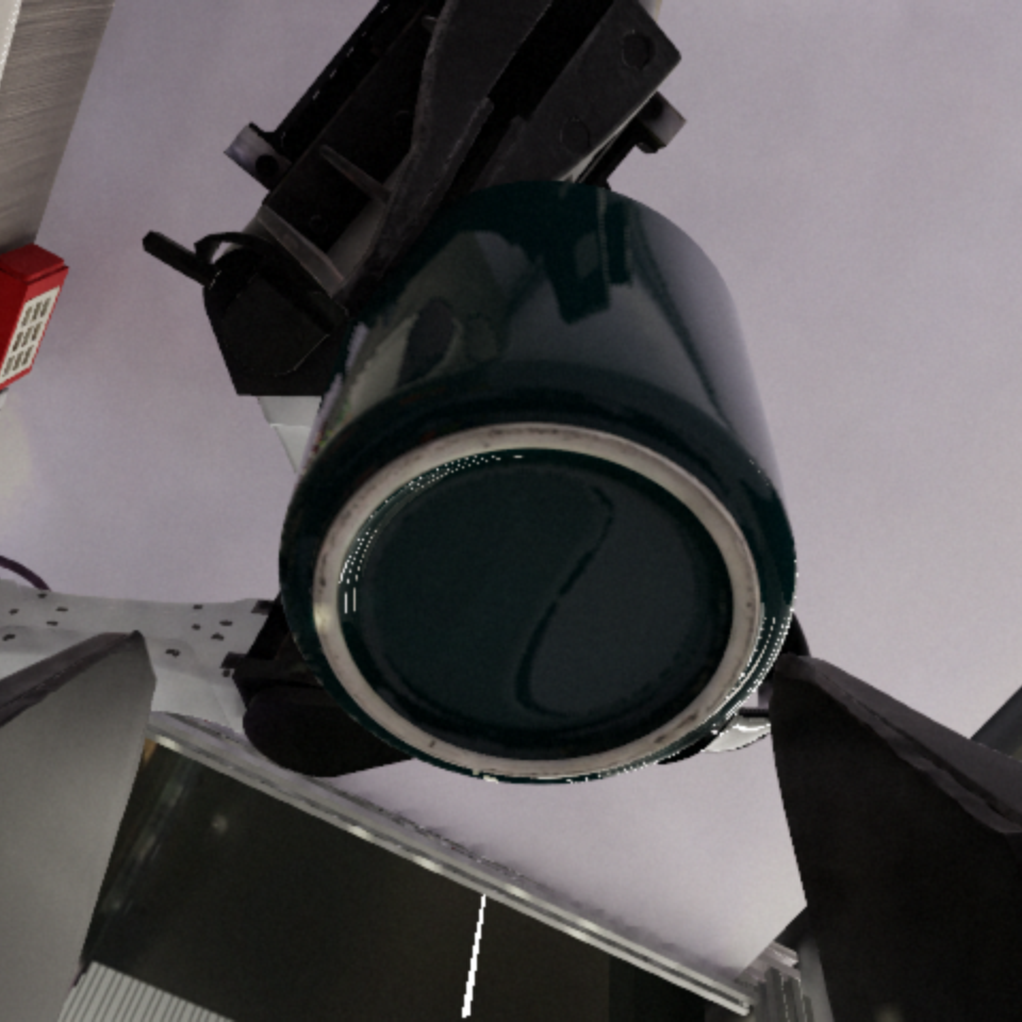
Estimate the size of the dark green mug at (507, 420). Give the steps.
Actual span ≈ 11.1 cm
Endpoints: (463, 196), (580, 781)
Span in pixels = sqrt((580 - 463)^2 + (781 - 196)^2) = 597 px
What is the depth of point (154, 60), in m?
0.791
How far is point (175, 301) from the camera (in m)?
0.877
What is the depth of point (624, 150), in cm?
29.2
